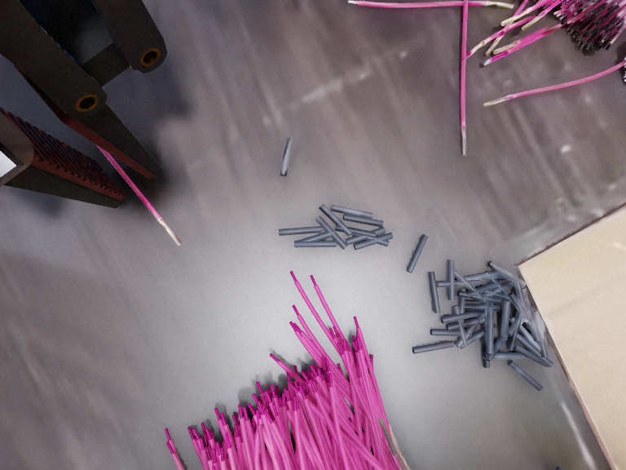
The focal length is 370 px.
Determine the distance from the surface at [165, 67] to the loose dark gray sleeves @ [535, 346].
The distance is about 22.8 cm.

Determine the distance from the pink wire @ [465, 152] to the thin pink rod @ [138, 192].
The distance is about 16.2 cm.

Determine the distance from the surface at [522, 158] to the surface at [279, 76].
The distance is about 13.4 cm.

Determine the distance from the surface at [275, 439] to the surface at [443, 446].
The distance is about 8.2 cm.

